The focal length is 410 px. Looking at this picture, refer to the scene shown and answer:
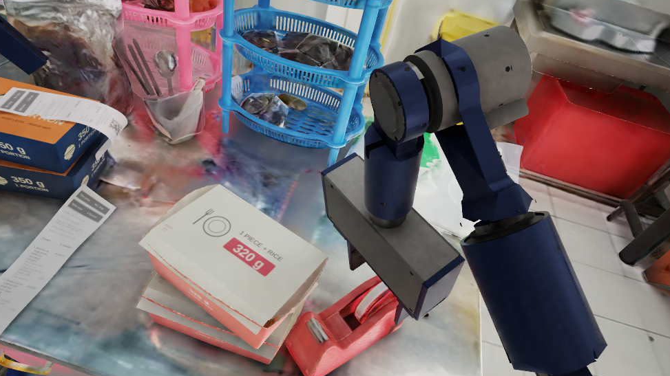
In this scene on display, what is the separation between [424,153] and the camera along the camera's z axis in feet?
2.67

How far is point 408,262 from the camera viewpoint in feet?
1.15

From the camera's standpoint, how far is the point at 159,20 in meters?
0.72

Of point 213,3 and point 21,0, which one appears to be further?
point 213,3

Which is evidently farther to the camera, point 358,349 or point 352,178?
point 358,349

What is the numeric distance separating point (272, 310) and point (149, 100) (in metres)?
0.49

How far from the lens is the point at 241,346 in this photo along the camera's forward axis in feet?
1.52

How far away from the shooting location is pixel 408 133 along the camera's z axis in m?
0.26

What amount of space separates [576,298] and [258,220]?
0.35 m

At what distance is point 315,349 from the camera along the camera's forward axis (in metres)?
0.48

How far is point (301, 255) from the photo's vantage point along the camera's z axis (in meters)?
0.48

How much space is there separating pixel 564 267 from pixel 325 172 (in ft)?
0.75

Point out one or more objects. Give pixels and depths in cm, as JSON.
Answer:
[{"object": "white receipt", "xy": [47, 251], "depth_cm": 56.3}, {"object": "food box", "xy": [253, 267], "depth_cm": 45.1}]

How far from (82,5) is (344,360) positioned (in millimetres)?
667

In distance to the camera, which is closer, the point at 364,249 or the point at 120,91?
the point at 364,249

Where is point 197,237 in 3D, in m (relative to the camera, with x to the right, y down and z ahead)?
(-0.155, 0.056, 0.466)

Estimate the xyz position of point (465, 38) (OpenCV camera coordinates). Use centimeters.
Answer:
(8.6, -9.8, 27.1)

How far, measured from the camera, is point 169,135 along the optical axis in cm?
75.3
